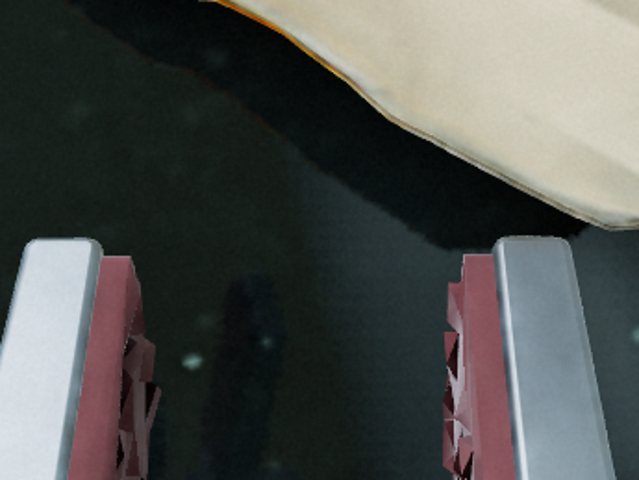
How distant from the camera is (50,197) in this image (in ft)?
0.621

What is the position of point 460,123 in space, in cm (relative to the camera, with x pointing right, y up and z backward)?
(1.6, 1.3, -16.4)

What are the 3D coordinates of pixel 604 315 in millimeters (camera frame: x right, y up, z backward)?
(38, -10, -200)

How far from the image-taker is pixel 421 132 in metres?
0.163

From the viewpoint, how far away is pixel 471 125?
16.4cm

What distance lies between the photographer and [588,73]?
16.6 centimetres

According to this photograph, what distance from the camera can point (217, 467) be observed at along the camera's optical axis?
0.627ft

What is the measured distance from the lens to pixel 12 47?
0.621 ft

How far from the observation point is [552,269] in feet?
0.333

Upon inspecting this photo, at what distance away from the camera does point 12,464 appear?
0.091 m

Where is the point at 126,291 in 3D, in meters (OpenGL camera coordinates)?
(-0.013, -0.004, -0.101)

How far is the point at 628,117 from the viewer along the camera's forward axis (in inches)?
6.44
